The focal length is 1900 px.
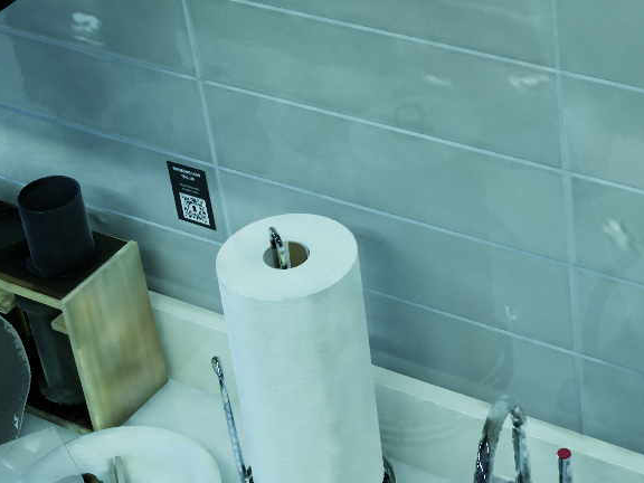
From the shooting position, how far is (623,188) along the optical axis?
1.645 meters

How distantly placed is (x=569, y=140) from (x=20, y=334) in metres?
0.785

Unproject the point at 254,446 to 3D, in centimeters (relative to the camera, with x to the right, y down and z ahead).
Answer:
(-6.6, 20.1, 186.7)

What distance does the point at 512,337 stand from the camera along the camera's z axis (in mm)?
1832

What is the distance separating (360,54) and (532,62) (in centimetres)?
18.4

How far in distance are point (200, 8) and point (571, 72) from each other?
40.1cm

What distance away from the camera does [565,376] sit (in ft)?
5.975

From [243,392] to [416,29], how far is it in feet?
1.306

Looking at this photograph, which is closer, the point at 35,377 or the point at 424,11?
the point at 424,11

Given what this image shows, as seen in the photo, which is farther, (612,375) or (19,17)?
(19,17)

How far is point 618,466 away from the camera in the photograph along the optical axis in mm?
1814

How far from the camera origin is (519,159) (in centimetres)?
169.6

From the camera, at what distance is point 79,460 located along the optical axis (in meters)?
2.060

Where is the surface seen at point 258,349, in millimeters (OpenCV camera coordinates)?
(-59, 100, 1766)

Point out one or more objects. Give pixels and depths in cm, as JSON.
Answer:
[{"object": "black canister", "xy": [58, 234], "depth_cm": 198.9}, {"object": "paper towel holder", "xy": [239, 466], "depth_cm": 189.4}]

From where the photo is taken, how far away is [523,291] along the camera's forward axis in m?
1.788

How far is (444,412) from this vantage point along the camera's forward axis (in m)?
1.918

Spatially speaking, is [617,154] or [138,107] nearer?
[617,154]
